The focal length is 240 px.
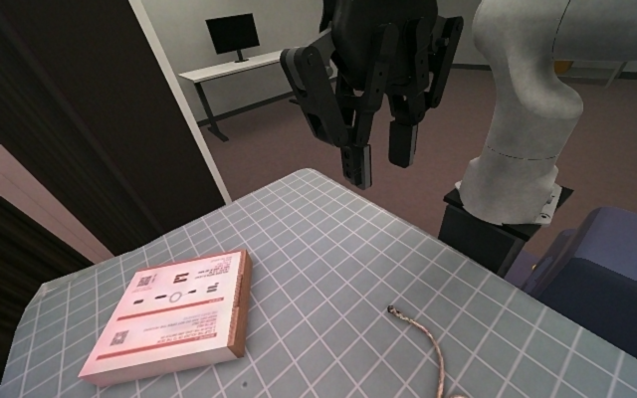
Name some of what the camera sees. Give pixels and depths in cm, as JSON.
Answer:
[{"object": "tangled rope", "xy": [393, 311], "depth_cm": 36.7}]

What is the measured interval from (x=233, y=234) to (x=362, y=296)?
32.8 cm

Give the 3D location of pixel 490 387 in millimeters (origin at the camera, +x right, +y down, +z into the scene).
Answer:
(210, 231, 291)

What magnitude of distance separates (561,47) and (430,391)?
18.77 inches

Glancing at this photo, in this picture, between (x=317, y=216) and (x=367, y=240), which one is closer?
(x=367, y=240)

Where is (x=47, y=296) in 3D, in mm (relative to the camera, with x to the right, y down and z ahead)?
(-557, 199, 488)

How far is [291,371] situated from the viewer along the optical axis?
330 millimetres

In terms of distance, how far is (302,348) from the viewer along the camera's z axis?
13.82 inches

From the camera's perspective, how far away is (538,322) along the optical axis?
1.110 ft

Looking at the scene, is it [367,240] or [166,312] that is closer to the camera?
[166,312]

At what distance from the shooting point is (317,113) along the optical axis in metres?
0.139

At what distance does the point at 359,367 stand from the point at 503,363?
7.25 inches

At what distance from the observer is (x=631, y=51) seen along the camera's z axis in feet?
0.907

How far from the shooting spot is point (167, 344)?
333 mm

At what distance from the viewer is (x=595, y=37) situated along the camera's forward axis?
285 millimetres

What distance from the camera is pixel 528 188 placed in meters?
0.427

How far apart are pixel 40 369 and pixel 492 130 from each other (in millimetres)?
852

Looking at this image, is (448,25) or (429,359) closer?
(448,25)
